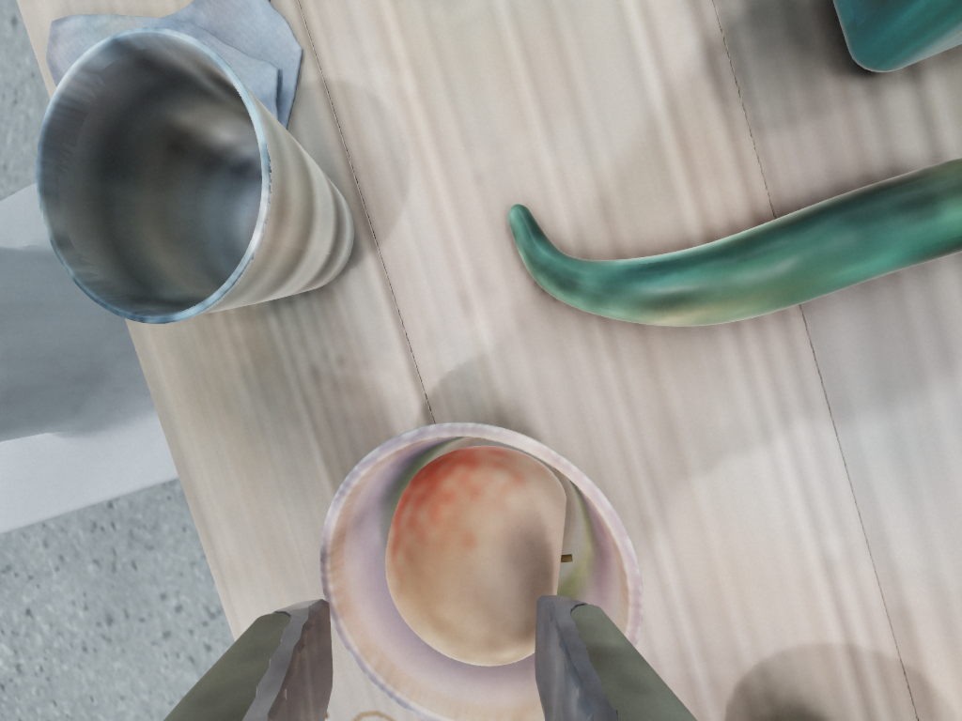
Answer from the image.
Determine whether the long green vegetable located at (872, 248) is positioned to the right of the gripper in the frame. Answer: Yes
How should the jaws travel relative to themselves to get to the round fruit located at (456, 573)? Reply in plain English. Answer: Go 3 millimetres right, 10 millimetres up and 9 millimetres forward.
Would the jaws have to travel up or down in the wrist-cam image to be aimed directly at the spot at pixel (923, 182)? Reply in plain English. Answer: I'd say up.
From the wrist cam's point of view, where is the spot at pixel (807, 321) relative to the gripper's aim, horizontally and vertically? Reply in plain English. Answer: 128 millimetres right and 78 millimetres up in the tool frame.
Based on the wrist camera, what up or down move of the end effector aligns it with the long green vegetable located at (872, 248)? Reply in plain English. Answer: Nudge it 100 millimetres up.
How far laterally do the gripper fingers have to travel to be aligned with the spot at pixel (923, 182)? Reply in plain English. Answer: For the spot at pixel (923, 182): 136 millimetres right.
Is the tool tip left of the spot at pixel (741, 490)? Answer: Yes
Tell me how far into the scene the spot at pixel (741, 490) sits, measured from the camera. Reply in plain English. Answer: It's 159 millimetres away.
